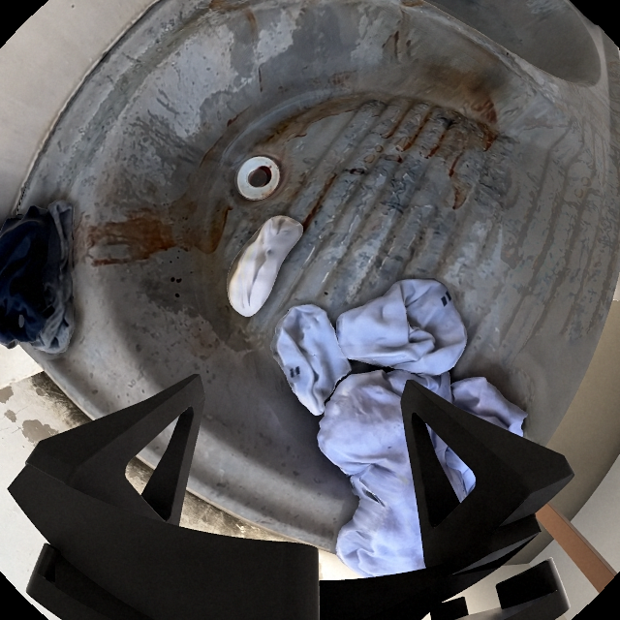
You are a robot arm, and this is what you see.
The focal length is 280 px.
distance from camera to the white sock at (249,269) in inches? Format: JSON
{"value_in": 11.5}
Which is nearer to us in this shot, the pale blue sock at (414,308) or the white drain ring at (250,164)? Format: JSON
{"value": "pale blue sock"}
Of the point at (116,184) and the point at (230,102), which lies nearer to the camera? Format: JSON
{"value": "point at (116,184)"}
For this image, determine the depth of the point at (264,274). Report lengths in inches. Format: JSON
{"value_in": 11.6}
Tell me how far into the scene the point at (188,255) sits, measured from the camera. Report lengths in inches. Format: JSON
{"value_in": 12.9}
